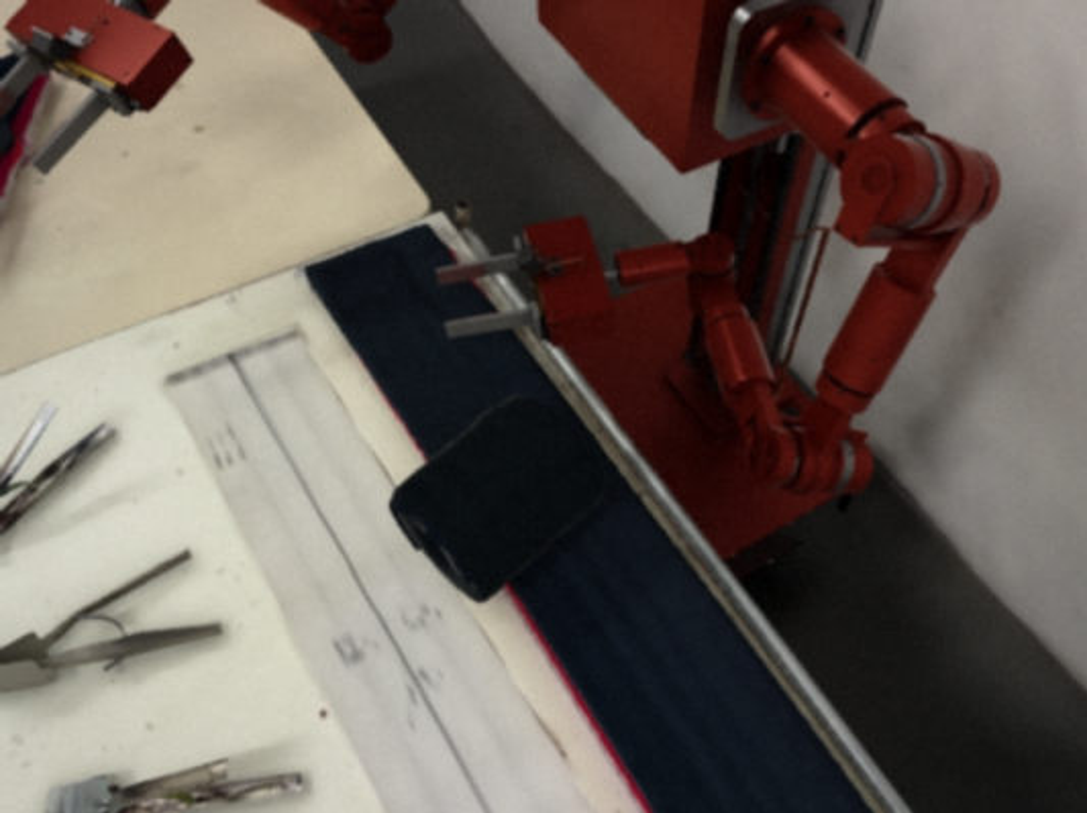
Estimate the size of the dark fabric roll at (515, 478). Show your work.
Actual size ≈ 18.5 cm
Endpoints: (428, 556), (573, 428)
Apparent size = √((573 − 428)² + (556 − 428)²) = 193 px
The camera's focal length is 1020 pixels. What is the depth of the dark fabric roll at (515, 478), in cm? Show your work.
Distance = focal length × actual size ÷ apparent size = 1020 × 18.5 ÷ 193 = 97.8 cm
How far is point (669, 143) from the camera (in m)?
1.063
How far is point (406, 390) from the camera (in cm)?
112.9
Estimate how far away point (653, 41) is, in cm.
100.6
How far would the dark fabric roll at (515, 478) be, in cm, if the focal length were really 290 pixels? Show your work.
Distance = focal length × actual size ÷ apparent size = 290 × 18.5 ÷ 193 = 27.8 cm
